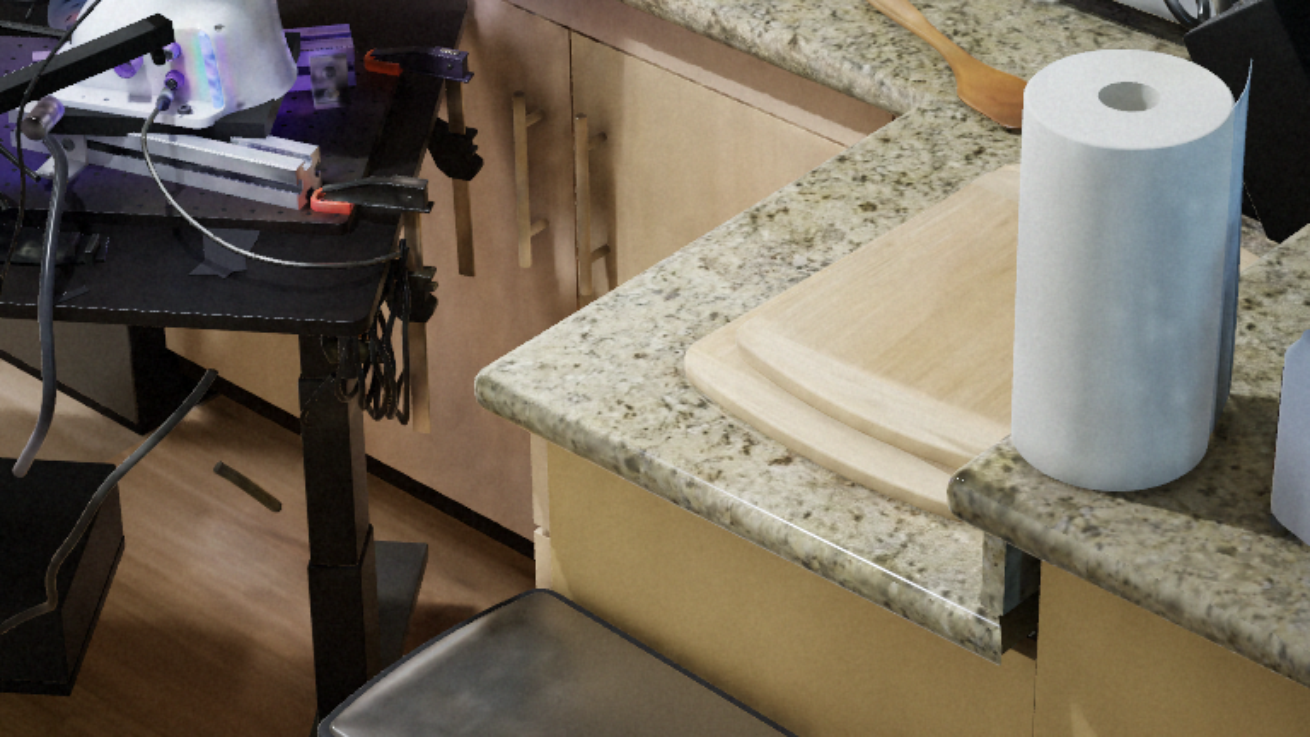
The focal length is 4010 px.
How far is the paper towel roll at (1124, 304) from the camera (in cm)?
278.8
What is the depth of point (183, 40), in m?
3.560
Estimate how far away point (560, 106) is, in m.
3.897
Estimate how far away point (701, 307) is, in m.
3.226
